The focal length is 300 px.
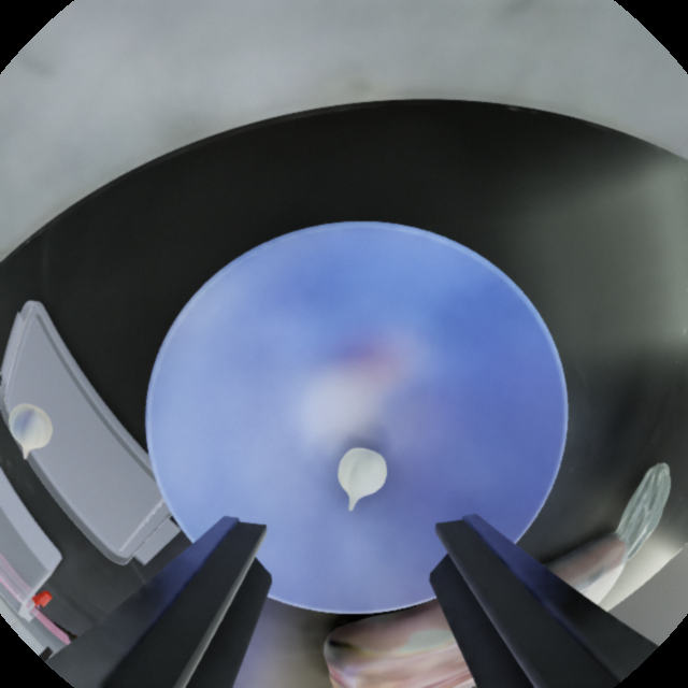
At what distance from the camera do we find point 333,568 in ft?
0.38

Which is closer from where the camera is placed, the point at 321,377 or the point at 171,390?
the point at 171,390

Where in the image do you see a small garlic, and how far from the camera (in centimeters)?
(359, 464), 13.2 centimeters

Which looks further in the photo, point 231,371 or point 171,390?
point 231,371

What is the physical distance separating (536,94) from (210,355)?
0.814 feet

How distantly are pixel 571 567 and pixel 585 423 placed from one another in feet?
0.42

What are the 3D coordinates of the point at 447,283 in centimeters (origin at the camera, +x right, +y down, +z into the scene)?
(3.8, -2.2, 10.5)

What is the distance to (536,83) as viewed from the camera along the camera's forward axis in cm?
11.0

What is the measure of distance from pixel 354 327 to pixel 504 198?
0.389 feet

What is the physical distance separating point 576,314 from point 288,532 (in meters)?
0.21

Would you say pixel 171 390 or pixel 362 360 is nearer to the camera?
pixel 171 390

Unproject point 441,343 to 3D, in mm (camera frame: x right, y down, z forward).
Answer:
(45, 0, 134)

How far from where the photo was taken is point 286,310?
125 mm

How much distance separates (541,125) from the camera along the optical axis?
13.9 centimetres

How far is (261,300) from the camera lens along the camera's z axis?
0.366 ft

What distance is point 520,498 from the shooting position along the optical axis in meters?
0.10

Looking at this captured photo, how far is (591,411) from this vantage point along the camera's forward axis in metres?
0.16

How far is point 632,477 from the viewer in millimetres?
163
